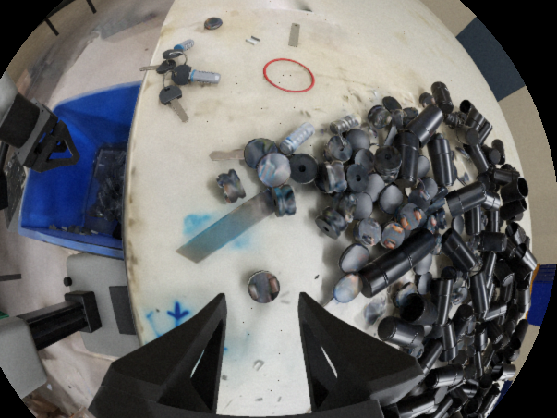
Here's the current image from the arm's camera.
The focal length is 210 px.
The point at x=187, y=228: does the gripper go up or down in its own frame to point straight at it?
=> up
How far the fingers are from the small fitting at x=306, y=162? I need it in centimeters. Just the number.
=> 8.9
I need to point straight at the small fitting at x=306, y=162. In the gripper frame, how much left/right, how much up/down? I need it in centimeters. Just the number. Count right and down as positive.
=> [2.9, -7.2]
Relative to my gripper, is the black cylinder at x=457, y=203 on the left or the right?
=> right
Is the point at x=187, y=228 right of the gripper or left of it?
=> left
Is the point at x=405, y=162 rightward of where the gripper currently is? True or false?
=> True.
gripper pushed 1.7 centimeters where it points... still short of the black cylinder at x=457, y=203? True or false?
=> True.
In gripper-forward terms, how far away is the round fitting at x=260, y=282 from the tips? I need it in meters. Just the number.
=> 0.015
